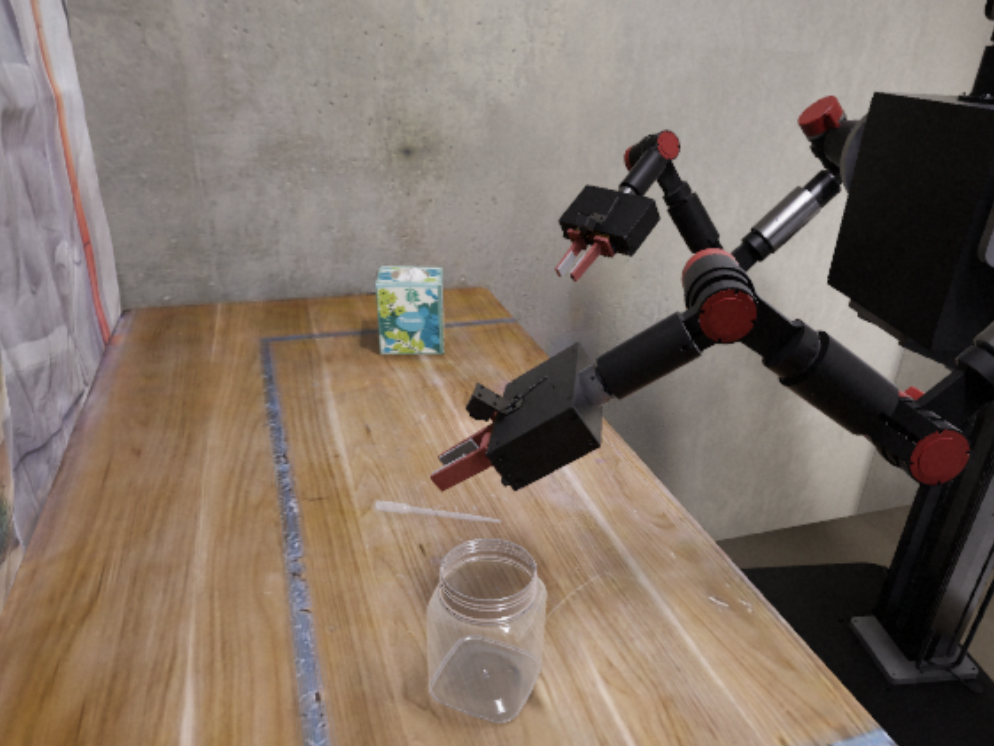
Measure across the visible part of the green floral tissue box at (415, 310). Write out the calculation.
Real size ≈ 11.2 cm
Edges: (377, 310), (442, 310)
Apparent size = 442 - 377 = 65 px
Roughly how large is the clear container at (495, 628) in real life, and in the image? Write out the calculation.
Real size ≈ 15.0 cm
Edges: (478, 717), (491, 538)
Apparent size = sqrt((491 - 478)^2 + (717 - 538)^2) = 179 px
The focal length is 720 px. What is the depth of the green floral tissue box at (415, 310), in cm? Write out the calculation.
Distance = focal length * real size / apparent size = 720 * 11.2 / 65 = 124.1 cm
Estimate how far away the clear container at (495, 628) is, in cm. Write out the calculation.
Distance = focal length * real size / apparent size = 720 * 15.0 / 179 = 60.3 cm
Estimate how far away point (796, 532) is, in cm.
235.7
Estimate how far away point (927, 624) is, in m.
1.366
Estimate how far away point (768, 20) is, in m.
1.603
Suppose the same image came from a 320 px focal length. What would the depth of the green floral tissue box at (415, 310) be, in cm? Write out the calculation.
Distance = focal length * real size / apparent size = 320 * 11.2 / 65 = 55.1 cm
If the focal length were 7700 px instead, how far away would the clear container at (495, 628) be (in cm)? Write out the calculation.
Distance = focal length * real size / apparent size = 7700 * 15.0 / 179 = 645.3 cm
